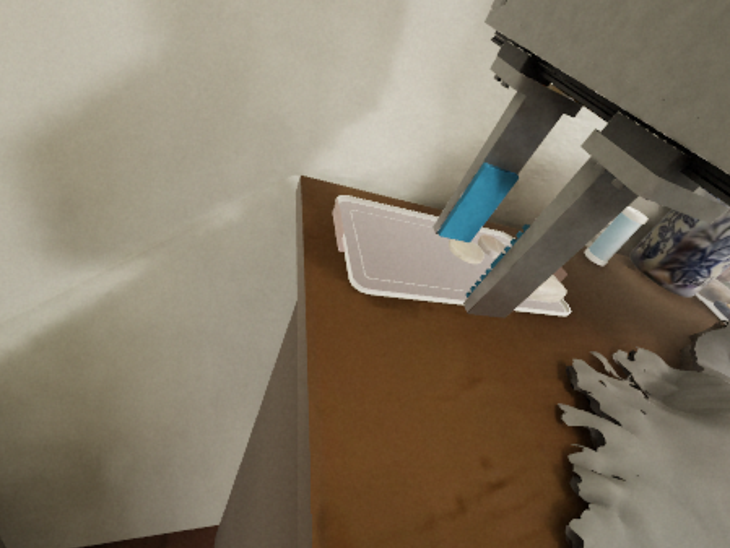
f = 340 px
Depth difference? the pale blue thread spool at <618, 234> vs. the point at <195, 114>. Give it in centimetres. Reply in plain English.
Just about 8.6 centimetres.
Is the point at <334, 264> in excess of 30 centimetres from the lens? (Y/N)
N
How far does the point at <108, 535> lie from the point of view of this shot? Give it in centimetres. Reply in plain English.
Looks like 64.6 centimetres.
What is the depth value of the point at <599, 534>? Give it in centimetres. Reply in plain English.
I'd say 12.0 centimetres.
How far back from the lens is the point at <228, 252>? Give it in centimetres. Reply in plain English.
Depth: 29.4 centimetres.
